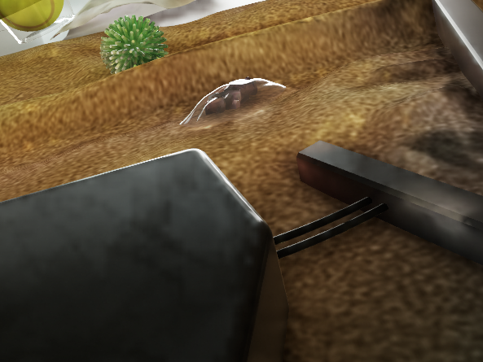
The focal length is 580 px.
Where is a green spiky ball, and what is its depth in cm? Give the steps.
Position in the image: (138, 40)
Edges: (101, 51), (159, 30)
Size in pixels = √((159 − 101)² + (51 − 30)²) = 62 px
True size ≈ 3.7 cm
Depth = focal length × true size / size in pixels = 580 × 3.7 / 62 = 34.6 cm
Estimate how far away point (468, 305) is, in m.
0.128
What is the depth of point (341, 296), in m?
0.139
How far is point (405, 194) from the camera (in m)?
0.151
